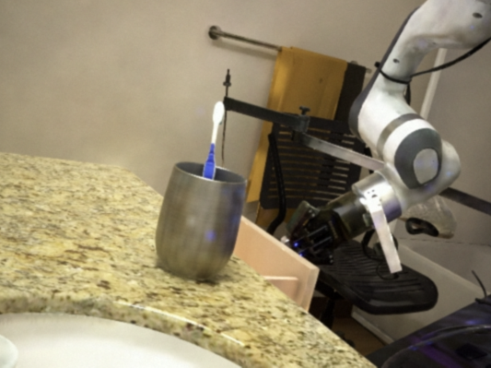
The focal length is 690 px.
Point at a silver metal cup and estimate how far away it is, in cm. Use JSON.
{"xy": [200, 248], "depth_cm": 70.3}
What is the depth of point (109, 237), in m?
0.791
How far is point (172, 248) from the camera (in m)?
0.708
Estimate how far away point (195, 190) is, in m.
0.695
